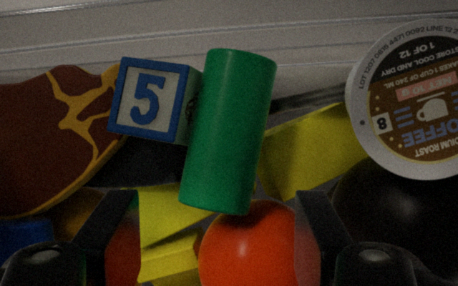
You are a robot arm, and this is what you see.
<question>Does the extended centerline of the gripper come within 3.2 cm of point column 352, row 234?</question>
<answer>No</answer>
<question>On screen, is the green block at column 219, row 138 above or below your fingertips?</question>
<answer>Above</answer>
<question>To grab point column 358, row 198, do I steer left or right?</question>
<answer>Right</answer>
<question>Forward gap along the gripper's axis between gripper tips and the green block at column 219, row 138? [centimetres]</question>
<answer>6.1 cm</answer>
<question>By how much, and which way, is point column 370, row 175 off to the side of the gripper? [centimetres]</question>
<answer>5.6 cm to the right</answer>
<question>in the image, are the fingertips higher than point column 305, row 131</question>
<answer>No</answer>
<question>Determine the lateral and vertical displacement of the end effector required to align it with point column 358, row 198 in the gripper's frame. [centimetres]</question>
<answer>5.1 cm to the right and 1.2 cm down</answer>
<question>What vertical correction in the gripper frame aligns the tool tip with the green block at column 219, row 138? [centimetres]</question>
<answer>1.0 cm up</answer>
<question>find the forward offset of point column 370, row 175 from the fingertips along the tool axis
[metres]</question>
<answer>0.061 m</answer>
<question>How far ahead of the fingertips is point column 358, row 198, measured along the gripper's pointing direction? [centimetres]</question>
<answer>5.8 cm</answer>
